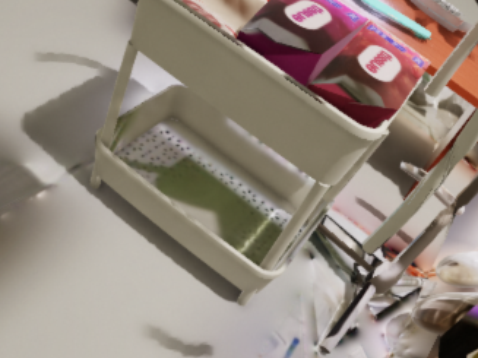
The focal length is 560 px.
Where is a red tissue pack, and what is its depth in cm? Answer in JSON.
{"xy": [373, 67], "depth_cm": 69.3}
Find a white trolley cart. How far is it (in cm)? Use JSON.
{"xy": [217, 189], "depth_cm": 98.1}
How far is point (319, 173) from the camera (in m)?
0.69
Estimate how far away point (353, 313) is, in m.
0.89
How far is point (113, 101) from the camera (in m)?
0.78
